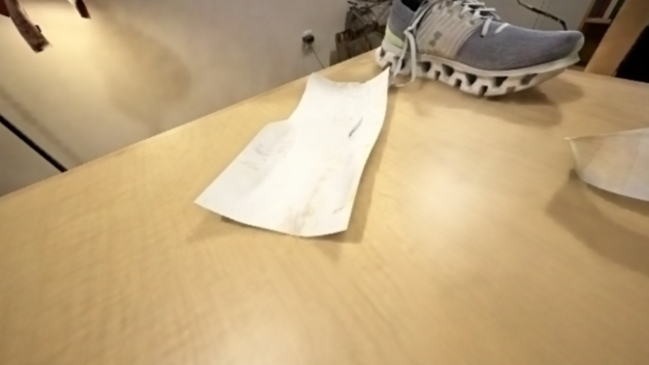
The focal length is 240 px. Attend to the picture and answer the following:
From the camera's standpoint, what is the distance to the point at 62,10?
107.7 cm

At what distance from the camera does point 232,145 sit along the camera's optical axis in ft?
0.993

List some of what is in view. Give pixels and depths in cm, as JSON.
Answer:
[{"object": "white paper", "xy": [273, 182], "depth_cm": 23.7}, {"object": "grey blue shoe", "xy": [461, 30], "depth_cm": 27.3}]

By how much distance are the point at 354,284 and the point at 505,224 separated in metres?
0.120

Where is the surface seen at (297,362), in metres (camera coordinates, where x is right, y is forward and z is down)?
(-0.013, 0.135, 0.098)

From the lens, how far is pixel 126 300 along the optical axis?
0.181 metres

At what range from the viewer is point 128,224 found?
23.5 centimetres

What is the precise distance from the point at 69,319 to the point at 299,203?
6.76 inches

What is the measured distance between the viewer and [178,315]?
6.56 inches

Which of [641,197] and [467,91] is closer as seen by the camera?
[641,197]

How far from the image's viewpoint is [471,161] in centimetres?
21.4

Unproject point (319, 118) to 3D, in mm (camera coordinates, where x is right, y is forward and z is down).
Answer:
(-4, 313, -86)

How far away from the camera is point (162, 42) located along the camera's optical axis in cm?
131.3

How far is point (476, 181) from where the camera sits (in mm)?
198

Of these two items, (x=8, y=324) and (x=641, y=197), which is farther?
(x=8, y=324)

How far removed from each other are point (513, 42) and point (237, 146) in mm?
343

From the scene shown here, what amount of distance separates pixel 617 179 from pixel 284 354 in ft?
0.813

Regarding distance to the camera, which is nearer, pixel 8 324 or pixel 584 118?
pixel 8 324
